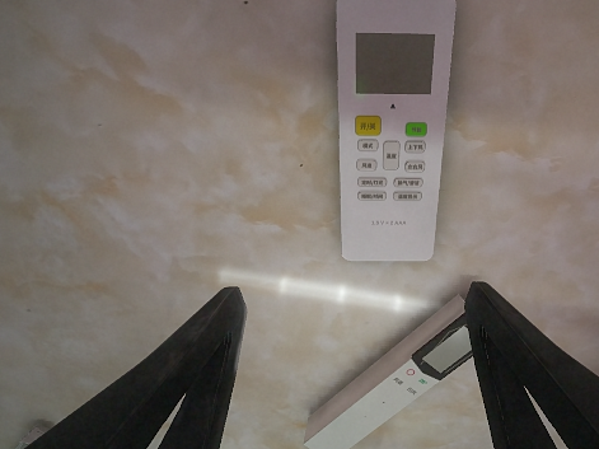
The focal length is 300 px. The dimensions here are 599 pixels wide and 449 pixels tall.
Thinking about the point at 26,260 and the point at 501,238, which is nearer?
the point at 501,238

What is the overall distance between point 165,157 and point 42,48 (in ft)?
0.238

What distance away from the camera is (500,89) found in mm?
130

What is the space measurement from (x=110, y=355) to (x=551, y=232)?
31.4cm

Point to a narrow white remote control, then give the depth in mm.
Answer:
[330, 421], 216 mm

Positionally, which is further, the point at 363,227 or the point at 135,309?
the point at 135,309

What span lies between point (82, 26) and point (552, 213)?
271mm

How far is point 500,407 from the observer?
7.5 cm

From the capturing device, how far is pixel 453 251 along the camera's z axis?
169 mm

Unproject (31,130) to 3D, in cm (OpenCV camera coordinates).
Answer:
(-13.6, -5.2, 20.0)

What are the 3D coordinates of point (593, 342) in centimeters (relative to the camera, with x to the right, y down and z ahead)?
(21.3, 8.6, 17.0)

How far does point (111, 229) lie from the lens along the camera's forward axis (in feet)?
0.705

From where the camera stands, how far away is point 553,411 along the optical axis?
51 mm

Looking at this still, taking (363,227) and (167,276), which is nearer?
(363,227)

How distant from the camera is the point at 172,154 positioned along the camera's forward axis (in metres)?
0.187

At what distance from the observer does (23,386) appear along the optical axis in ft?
0.933

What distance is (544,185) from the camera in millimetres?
141

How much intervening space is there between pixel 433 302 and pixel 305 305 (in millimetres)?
86
